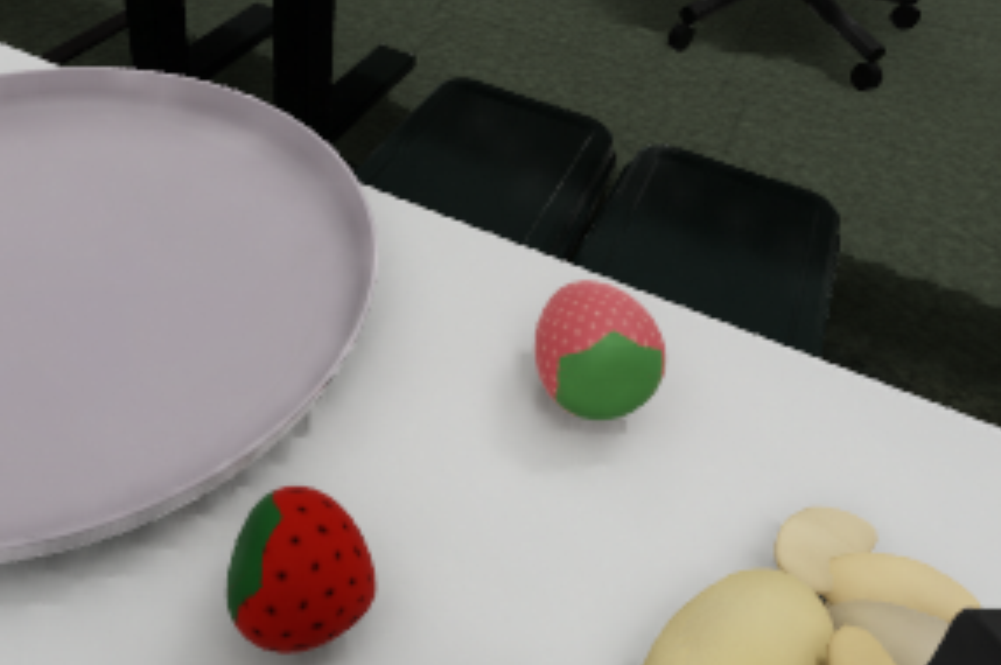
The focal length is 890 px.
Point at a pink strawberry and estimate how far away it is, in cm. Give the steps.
Position in the image: (579, 337)
Edge pixels: (600, 284), (600, 419)
Size in the image = 419 − 284 = 135 px
True size ≈ 4.8 cm
Depth = focal length × true size / size in the image = 890 × 4.8 / 135 = 31.6 cm
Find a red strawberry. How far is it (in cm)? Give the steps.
Position in the image: (299, 530)
Edge pixels: (227, 570), (373, 570)
Size in the image = 373 − 227 = 146 px
True size ≈ 4.1 cm
Depth = focal length × true size / size in the image = 890 × 4.1 / 146 = 25.0 cm
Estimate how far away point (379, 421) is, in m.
0.325
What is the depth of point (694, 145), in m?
1.563
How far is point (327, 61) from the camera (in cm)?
135.9
